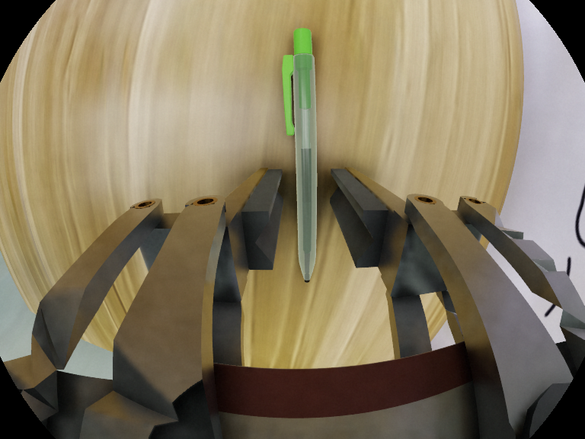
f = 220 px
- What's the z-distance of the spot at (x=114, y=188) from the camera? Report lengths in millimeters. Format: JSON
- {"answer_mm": 108}
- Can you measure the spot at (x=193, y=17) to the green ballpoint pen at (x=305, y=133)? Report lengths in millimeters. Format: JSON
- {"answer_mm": 93}
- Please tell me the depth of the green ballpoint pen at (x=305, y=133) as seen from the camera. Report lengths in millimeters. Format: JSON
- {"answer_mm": 100}
